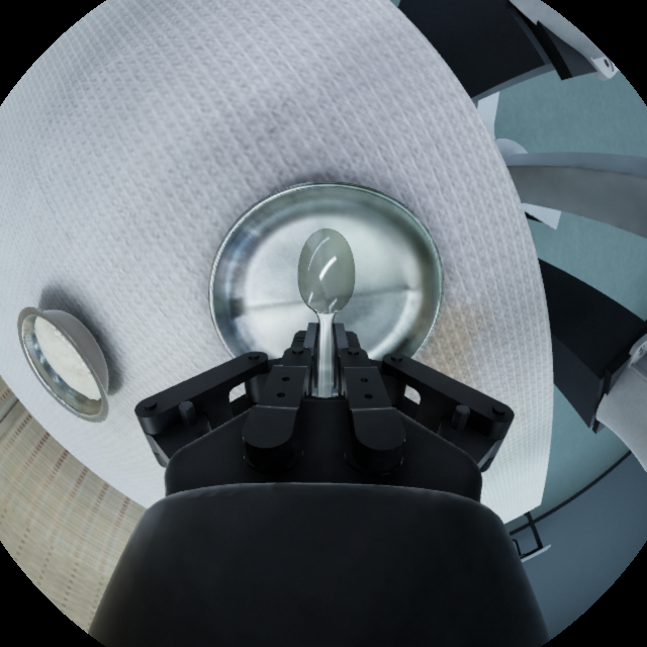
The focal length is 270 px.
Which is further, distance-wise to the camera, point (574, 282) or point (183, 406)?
point (574, 282)

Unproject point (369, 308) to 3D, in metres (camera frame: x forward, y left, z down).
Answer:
(0.171, -0.030, -0.009)

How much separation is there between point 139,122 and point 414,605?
221 millimetres

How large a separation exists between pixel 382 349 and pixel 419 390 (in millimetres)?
91

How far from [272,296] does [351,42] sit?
0.168 metres

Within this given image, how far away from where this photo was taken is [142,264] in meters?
0.157

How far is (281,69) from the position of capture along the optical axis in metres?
0.101

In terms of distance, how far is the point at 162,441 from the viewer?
0.068 metres

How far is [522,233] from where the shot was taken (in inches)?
5.57

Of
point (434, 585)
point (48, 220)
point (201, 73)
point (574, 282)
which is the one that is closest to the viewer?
point (434, 585)

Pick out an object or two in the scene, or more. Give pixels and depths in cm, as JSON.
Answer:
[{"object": "silver bowl", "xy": [99, 369], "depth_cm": 17.4}]

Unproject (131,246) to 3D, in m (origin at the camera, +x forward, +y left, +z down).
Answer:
(0.150, 0.135, -0.054)

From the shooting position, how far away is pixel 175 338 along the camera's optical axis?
0.185 metres

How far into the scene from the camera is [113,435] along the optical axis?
26.3 centimetres

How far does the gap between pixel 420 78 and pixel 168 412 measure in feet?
0.658

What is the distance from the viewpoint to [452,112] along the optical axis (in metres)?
0.110

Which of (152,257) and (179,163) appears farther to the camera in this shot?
(152,257)

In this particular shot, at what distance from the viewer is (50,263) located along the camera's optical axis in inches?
5.96
